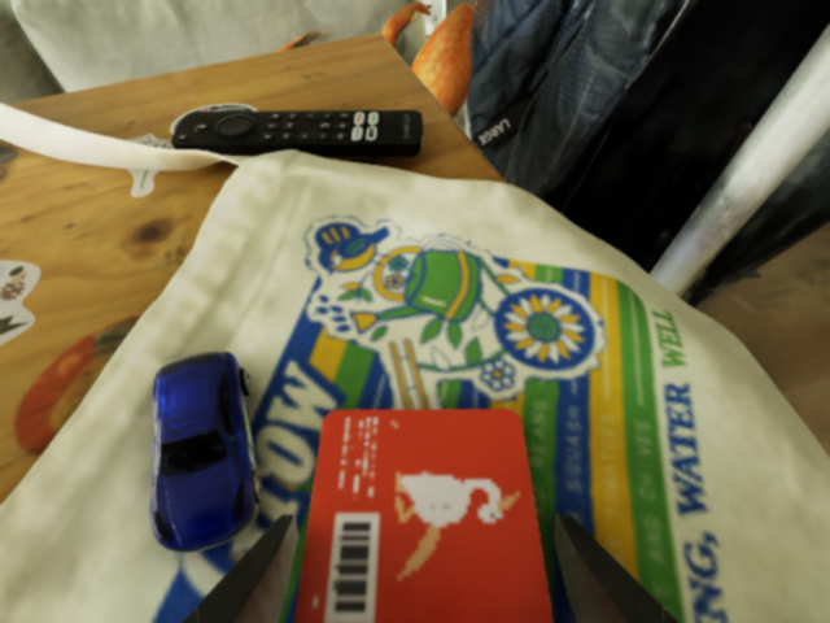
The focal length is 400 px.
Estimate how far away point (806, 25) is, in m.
0.390
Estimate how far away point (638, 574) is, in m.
0.128
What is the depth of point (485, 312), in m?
0.187
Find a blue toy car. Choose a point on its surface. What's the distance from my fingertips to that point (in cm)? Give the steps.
Where the fingertips would meet: pixel (425, 526), depth: about 12.6 cm
Blue toy car: pixel (193, 457), depth: about 13.3 cm
Ahead = object depth - fingertip depth = 13.3 - 12.6 = 0.7 cm
Right of the fingertips: about -7.7 cm
Down from the fingertips: about -2.0 cm
Straight-line distance = sqrt(ahead^2 + right^2 + down^2) = sqrt(0.7^2 + (-7.7)^2 + (-2.0)^2) = 8.0 cm
